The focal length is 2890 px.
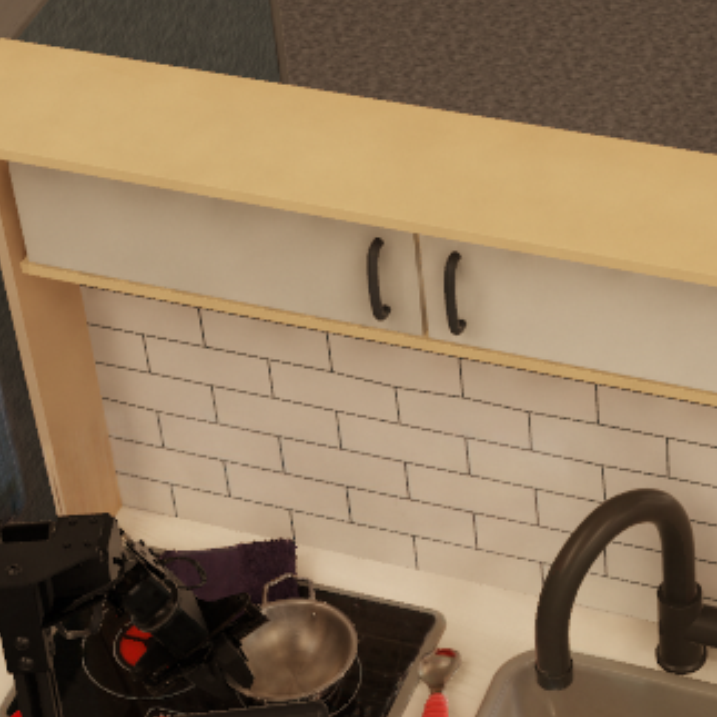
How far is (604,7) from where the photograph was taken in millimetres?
3802

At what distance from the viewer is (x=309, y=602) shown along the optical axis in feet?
6.80

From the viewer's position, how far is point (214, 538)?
2.20 metres

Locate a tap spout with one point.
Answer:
(611, 522)

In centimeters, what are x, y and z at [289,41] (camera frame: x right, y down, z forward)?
(-9.1, -41.8, 380.9)

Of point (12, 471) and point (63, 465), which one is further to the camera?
point (12, 471)

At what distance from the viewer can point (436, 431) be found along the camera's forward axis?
6.722 feet

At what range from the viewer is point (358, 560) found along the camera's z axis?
2.17m

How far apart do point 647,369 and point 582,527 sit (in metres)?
0.13

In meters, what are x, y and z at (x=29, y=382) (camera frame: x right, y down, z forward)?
(-0.234, 0.017, 2.066)

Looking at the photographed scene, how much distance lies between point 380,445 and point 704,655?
27.6 cm

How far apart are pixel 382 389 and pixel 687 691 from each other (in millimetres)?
302

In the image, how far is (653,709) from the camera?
2.06 metres

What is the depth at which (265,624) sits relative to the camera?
207.8 cm

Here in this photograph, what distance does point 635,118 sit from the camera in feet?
11.85

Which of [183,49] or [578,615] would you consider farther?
[183,49]

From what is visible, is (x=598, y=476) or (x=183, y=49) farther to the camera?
(x=183, y=49)

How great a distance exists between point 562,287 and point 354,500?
1.196 feet
